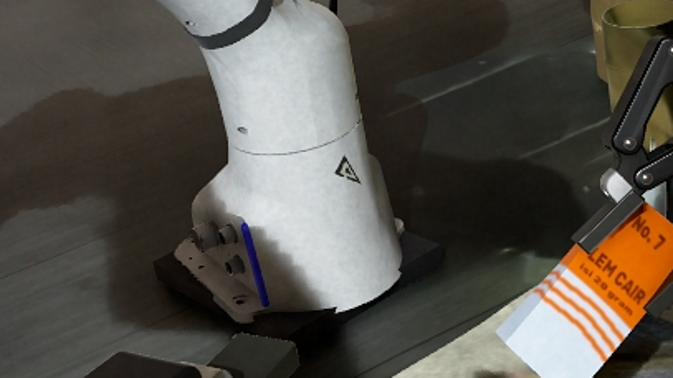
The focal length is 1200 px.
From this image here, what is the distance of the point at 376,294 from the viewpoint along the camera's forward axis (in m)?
0.982

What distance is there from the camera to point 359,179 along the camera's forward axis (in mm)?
961

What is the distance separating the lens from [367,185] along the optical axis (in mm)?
973

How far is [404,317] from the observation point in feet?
3.210

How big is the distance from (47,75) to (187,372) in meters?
1.448

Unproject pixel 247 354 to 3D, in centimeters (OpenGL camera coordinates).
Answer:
(-2.7, -5.0, -36.0)

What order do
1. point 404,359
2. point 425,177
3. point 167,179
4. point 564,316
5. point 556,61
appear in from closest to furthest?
1. point 564,316
2. point 404,359
3. point 425,177
4. point 167,179
5. point 556,61

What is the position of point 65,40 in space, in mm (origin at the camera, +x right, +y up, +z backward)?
(-417, 229, -1828)

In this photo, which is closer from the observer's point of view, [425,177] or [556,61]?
[425,177]

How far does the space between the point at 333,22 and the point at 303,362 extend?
268 mm

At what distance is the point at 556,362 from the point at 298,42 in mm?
390

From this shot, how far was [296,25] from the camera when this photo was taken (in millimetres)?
892

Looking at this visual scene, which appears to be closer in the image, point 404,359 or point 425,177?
point 404,359

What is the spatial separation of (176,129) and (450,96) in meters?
0.329

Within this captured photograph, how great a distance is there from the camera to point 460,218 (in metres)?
1.118

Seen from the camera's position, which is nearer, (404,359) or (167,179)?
(404,359)

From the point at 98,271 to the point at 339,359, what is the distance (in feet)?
1.028

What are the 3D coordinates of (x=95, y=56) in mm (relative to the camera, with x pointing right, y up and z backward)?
(-351, 193, -1732)

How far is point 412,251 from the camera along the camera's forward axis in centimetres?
103.0

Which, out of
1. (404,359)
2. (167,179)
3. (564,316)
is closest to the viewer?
(564,316)

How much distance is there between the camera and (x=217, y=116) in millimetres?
1451

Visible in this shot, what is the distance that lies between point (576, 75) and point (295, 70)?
0.570 meters

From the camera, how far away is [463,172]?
1.202 meters
